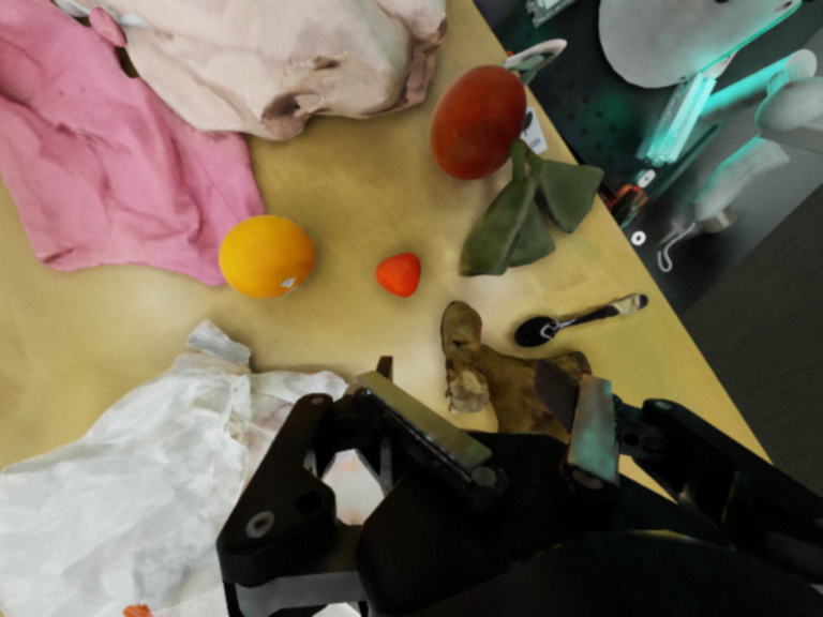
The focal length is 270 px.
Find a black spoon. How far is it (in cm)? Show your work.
Position in the image: (529, 336)
Edge pixels: (514, 339), (642, 294)
Size in pixels = √((642 - 514)² + (339 - 294)²) = 136 px
True size ≈ 14.8 cm
Distance from the camera = focal length · true size / size in pixels = 270 · 14.8 / 136 = 29.4 cm
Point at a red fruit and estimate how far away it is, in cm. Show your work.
Position in the image: (390, 272)
Edge pixels: (375, 275), (419, 275)
Size in pixels = 419 - 375 = 44 px
True size ≈ 4.2 cm
Distance from the camera = focal length · true size / size in pixels = 270 · 4.2 / 44 = 25.8 cm
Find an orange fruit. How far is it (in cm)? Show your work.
Position in the image: (255, 251)
Edge pixels: (224, 277), (307, 235)
Size in pixels = √((307 - 224)² + (277 - 235)²) = 93 px
True size ≈ 7.2 cm
Distance from the camera = focal length · true size / size in pixels = 270 · 7.2 / 93 = 20.9 cm
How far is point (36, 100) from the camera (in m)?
0.223
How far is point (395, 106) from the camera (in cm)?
23.3
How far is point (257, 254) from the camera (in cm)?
20.5
